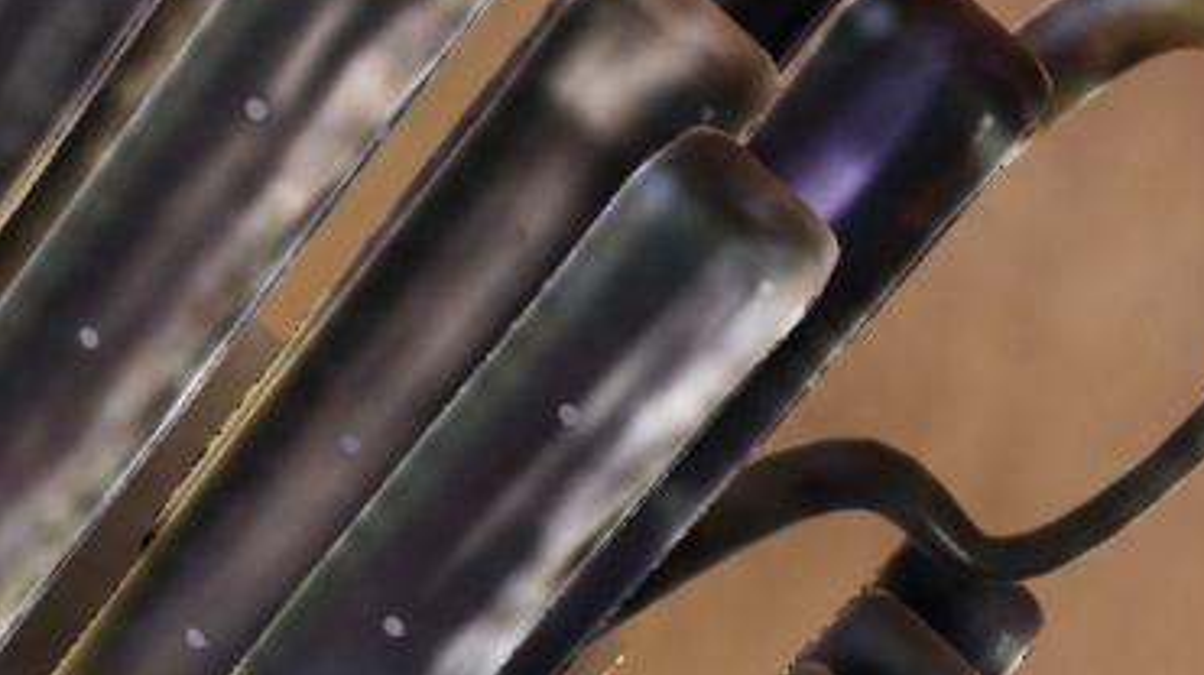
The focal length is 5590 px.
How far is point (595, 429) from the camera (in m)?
0.47
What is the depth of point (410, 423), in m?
0.50
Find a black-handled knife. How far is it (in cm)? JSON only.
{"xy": [270, 56], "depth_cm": 46.6}
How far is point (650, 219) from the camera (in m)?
0.46
